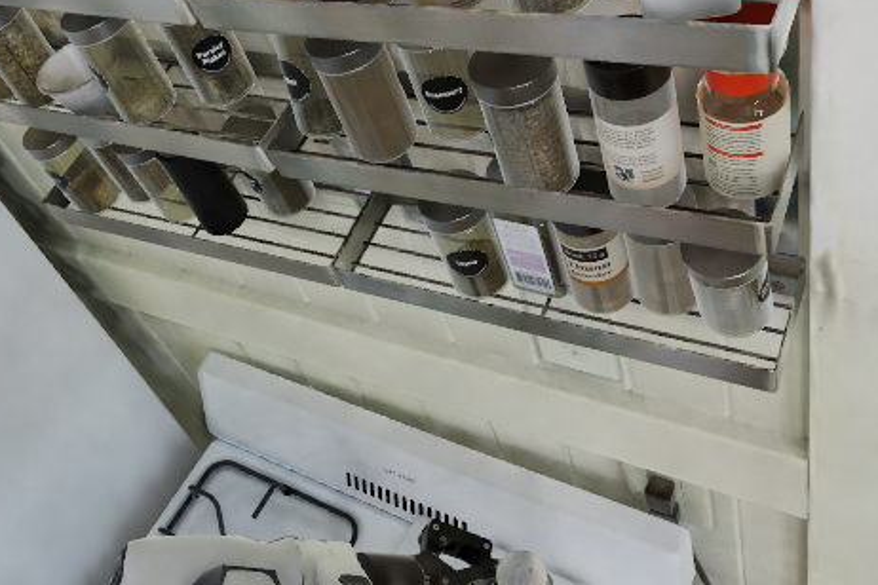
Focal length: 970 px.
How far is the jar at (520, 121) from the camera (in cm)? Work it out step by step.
Real size ≈ 4.1 cm
Opposite edges: (488, 129), (566, 112)
Size in the image = sqrt((566 - 488)^2 + (129 - 112)^2) = 80 px
Depth = focal length * real size / size in the image = 970 * 4.1 / 80 = 49.7 cm
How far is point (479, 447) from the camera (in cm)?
106.5
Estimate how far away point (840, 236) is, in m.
0.532
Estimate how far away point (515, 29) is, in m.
0.439
